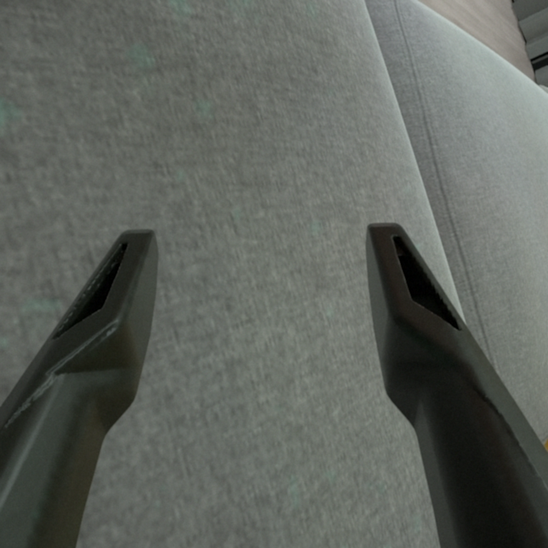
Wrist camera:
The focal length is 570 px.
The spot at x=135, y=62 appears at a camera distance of 18.9 centimeters.
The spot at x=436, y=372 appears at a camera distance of 7.4 centimeters.
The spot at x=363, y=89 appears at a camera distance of 33.5 centimeters.
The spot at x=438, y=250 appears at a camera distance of 39.7 centimeters.
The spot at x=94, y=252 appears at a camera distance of 16.2 centimeters.
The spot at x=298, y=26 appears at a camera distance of 28.3 centimeters.
